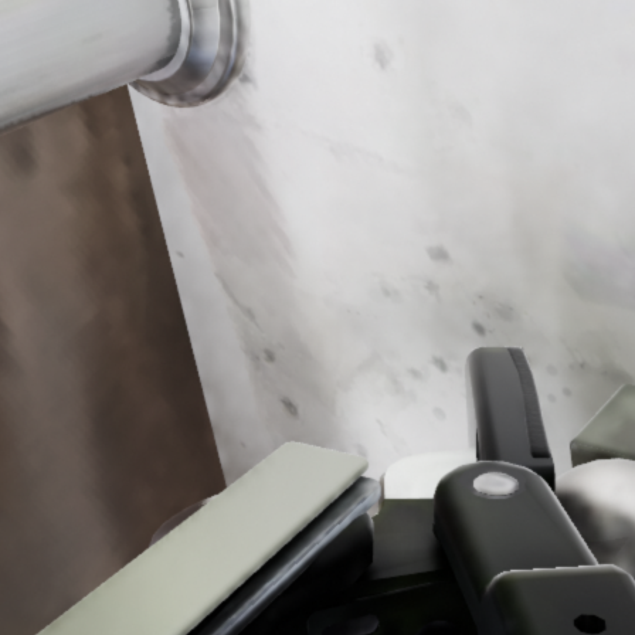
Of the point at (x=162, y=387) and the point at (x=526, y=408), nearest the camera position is the point at (x=526, y=408).
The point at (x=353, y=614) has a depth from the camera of 0.115 m.
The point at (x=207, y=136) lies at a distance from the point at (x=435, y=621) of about 0.145 m.
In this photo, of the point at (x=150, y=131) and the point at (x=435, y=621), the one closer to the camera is the point at (x=435, y=621).
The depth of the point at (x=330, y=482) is 0.115 m.
